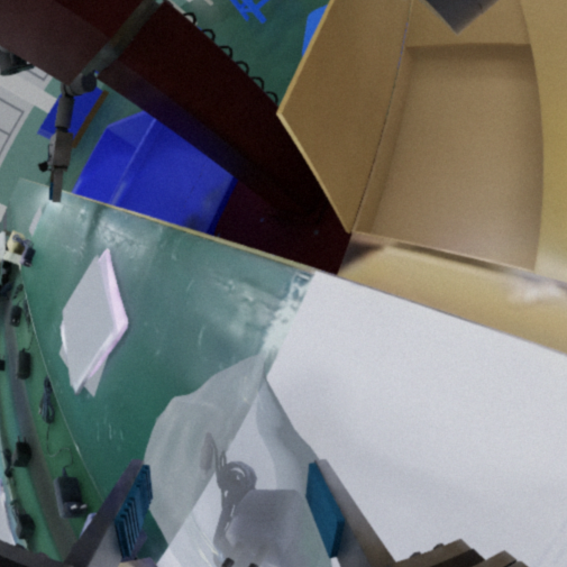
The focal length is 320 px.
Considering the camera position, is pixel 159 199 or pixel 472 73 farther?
pixel 159 199

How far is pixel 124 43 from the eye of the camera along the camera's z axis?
0.32 m

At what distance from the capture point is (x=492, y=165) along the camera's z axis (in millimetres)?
235

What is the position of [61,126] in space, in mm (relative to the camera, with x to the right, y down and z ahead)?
(-542, -390, 600)

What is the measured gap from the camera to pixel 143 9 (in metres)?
0.31

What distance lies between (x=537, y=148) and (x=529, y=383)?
0.676ft

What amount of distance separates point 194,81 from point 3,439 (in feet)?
3.39

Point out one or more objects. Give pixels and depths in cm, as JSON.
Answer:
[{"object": "white plastic bag", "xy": [85, 335], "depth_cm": 37.1}, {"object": "power adapter", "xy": [67, 492], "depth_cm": 30.9}]

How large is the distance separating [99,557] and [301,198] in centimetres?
68.8

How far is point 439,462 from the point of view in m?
0.15

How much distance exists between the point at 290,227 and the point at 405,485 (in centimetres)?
67.5

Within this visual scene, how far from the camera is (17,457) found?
0.43m

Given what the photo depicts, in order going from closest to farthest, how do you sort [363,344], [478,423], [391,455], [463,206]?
1. [478,423]
2. [391,455]
3. [363,344]
4. [463,206]

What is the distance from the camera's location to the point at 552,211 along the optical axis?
0.17 metres

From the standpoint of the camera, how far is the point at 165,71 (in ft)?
1.25

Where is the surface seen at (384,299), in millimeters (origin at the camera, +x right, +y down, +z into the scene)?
(63, 10, 197)

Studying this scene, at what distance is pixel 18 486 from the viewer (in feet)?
1.54

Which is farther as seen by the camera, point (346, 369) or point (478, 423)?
point (346, 369)
